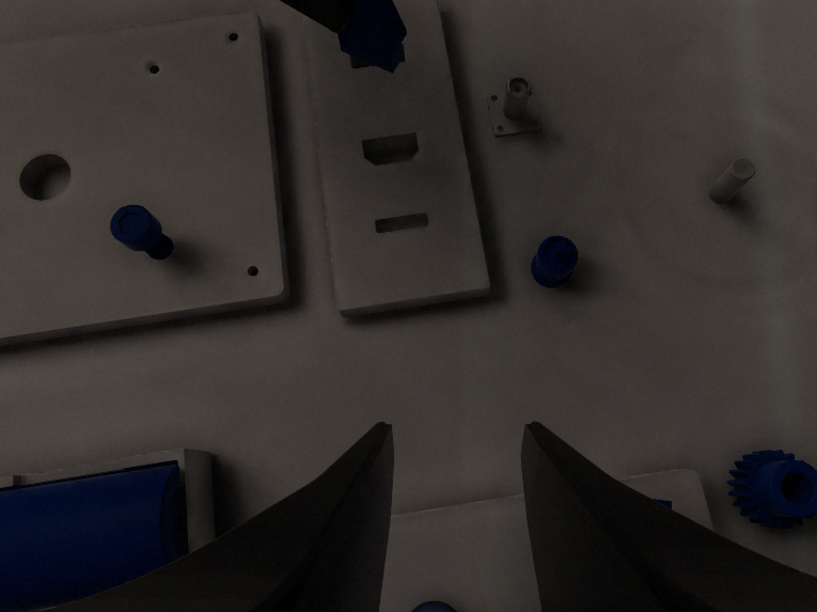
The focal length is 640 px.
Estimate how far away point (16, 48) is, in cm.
23.2
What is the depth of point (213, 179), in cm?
21.7
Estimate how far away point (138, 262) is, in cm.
20.9
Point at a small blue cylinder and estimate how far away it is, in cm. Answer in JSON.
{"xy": [142, 230], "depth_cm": 19.1}
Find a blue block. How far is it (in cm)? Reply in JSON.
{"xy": [366, 35], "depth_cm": 18.6}
